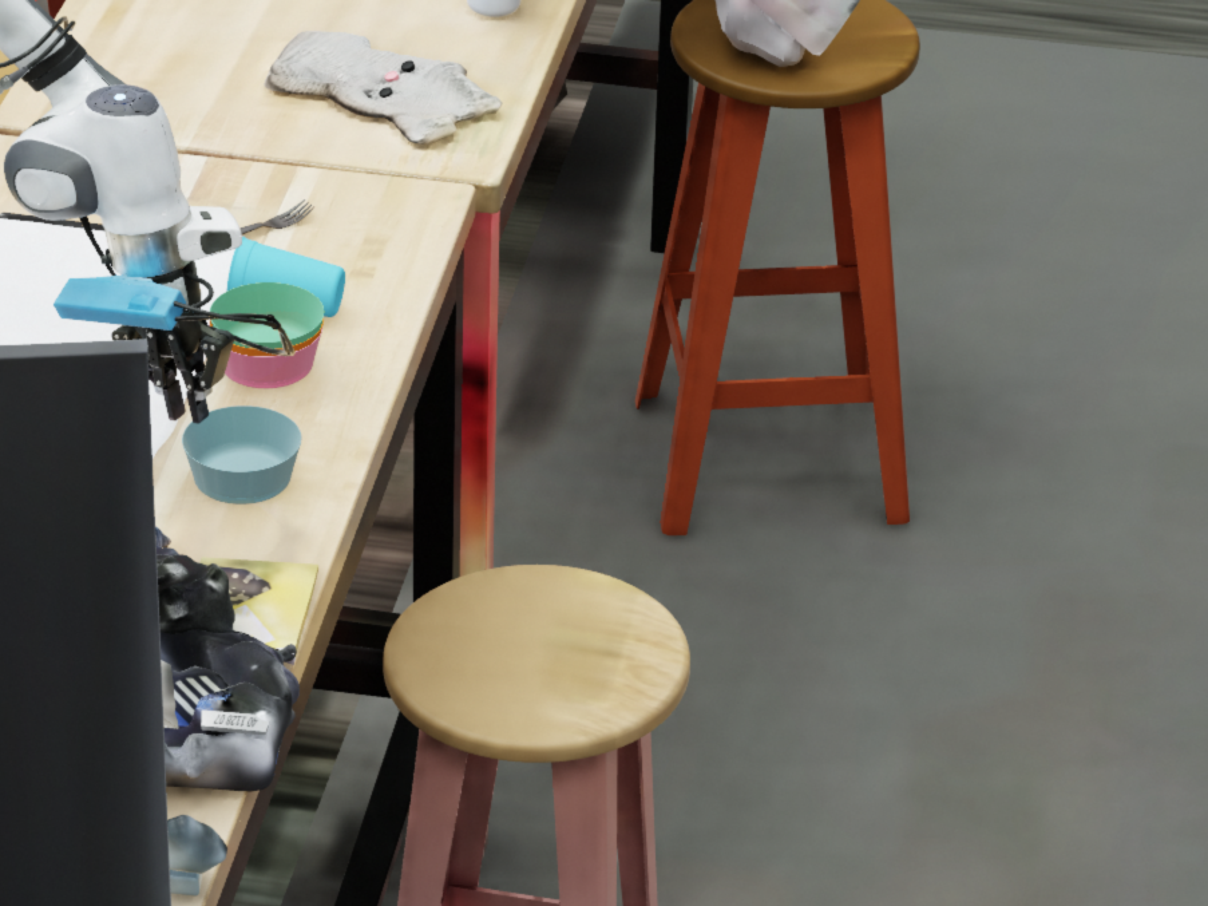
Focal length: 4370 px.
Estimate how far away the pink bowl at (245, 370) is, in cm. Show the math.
Actual size ≈ 9.4 cm
Edge pixels: (227, 376), (315, 355)
Apparent size = √((315 - 227)² + (376 - 355)²) = 90 px
Depth = focal length × actual size / apparent size = 4370 × 9.4 / 90 = 456.4 cm
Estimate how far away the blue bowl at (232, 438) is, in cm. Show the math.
Actual size ≈ 11.0 cm
Edge pixels: (186, 455), (296, 455)
Apparent size = 296 - 186 = 110 px
Depth = focal length × actual size / apparent size = 4370 × 11.0 / 110 = 437.0 cm
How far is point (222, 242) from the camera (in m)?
4.317
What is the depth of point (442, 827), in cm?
477.7
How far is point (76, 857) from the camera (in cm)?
324.2
